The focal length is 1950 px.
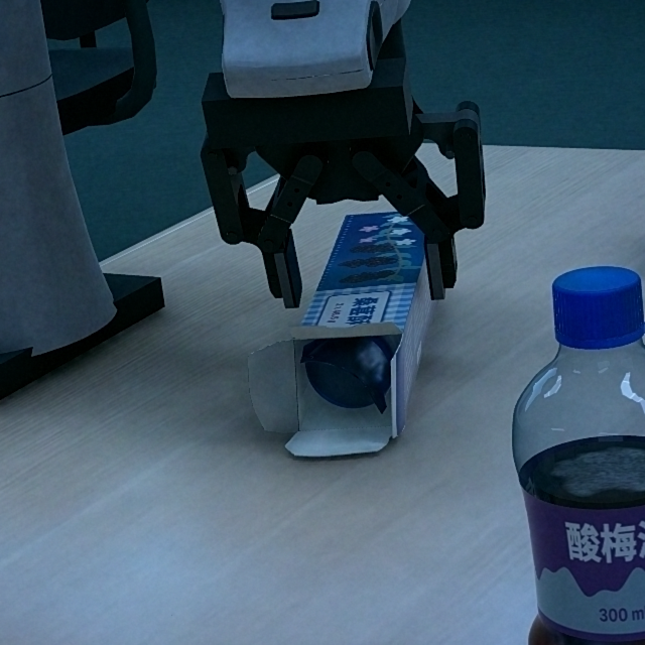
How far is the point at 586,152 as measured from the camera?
140.0cm

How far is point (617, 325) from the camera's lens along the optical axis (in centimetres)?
61.4

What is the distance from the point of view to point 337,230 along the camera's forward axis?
1.283m

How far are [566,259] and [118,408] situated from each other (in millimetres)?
307

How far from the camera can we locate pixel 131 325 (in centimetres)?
113.4

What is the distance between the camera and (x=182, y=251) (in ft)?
4.189

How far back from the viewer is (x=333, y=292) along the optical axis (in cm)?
99.4

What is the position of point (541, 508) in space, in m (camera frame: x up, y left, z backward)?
(-0.060, -0.071, -0.631)

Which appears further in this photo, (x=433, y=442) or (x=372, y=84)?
(x=433, y=442)

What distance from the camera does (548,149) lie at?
4.660 feet

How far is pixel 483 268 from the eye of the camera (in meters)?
1.168

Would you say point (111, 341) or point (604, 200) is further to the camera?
point (604, 200)

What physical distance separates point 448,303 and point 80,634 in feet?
1.315

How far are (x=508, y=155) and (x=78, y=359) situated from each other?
1.461 feet

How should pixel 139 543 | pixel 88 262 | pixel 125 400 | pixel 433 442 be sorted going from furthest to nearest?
pixel 88 262
pixel 125 400
pixel 433 442
pixel 139 543

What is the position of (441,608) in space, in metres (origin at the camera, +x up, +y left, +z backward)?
(-0.111, -0.047, -0.760)

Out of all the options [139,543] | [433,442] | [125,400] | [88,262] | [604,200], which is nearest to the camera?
[139,543]

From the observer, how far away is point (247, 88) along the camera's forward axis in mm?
846

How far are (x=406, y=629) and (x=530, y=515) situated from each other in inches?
4.89

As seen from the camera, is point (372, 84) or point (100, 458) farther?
point (100, 458)

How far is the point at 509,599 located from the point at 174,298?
466 mm

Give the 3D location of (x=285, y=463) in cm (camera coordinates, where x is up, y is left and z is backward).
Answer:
(-6.6, 1.7, -91.7)

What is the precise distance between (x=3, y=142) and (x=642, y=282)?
36.6 cm
